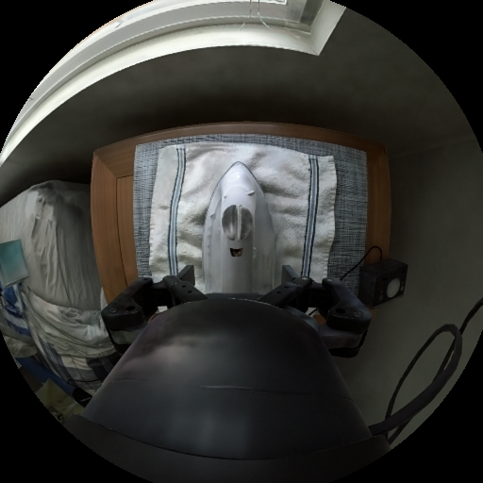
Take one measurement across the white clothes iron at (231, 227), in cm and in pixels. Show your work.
Physical size ≈ 10.2 cm
Edge pixels: (203, 227), (274, 227)
Size in the image = 274 − 203 = 71 px
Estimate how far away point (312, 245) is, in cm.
28.7
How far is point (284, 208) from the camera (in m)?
0.275
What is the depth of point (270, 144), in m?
0.260
